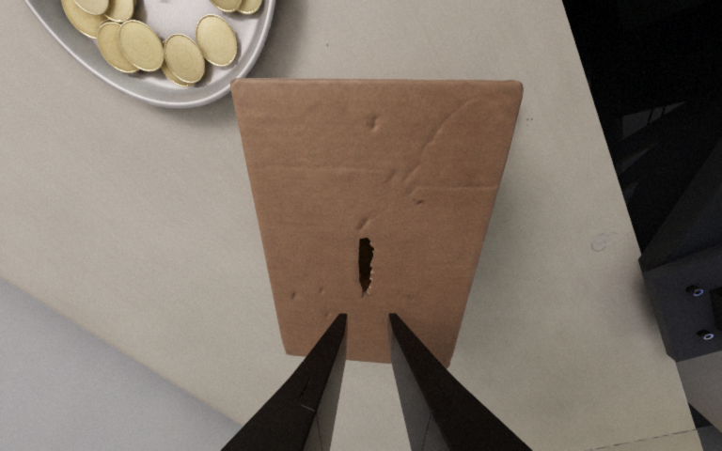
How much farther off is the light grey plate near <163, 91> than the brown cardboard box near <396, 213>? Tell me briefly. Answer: That's about 7.0 cm.
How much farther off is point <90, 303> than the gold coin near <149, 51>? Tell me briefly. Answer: That's about 14.6 cm.
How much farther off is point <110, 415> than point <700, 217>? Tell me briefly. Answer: That's about 13.6 cm.
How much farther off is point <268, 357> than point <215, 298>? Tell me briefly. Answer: That's about 4.7 cm.
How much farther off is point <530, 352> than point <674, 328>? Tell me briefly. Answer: That's about 7.6 cm.
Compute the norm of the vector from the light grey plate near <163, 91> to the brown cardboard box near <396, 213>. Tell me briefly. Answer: Close to 23.3 cm.
